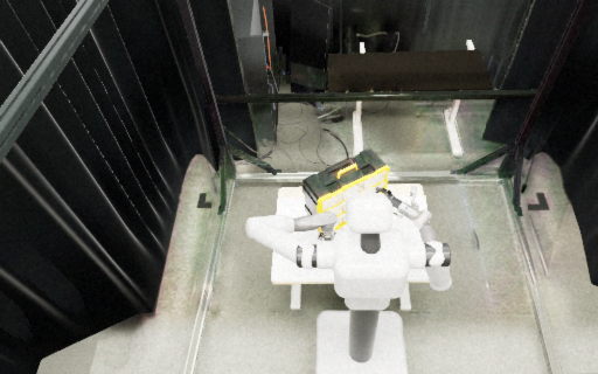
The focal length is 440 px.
Query: How far away from the viewer does pixel [478, 188] sit? I need it in metres. No need to be exact. Tell me briefly.
Result: The z-distance from the camera to pixel [478, 188] is 3.3 m.
Query: Now find how far pixel [283, 330] is from pixel [551, 261]. I need it in metres. No need to be exact. Tell me briefly.
Result: Taking depth into account, pixel [551, 261] and pixel [283, 330] are 1.8 m apart.
Query: What's the distance to pixel [53, 163] from the camera position? I need it in metres. No need to be exact. Tell me briefly.
Result: Along the camera's viewing axis, pixel [53, 163] is 1.9 m out.
Query: camera to pixel [143, 361] distance pls
I need it in metres. No need to be exact. Tell me briefly.
Result: The camera is separated from pixel [143, 361] by 2.7 m.
Query: Check whether the distance from the camera to pixel [187, 54] exceeds 2 m. (yes/no)
Result: Yes.
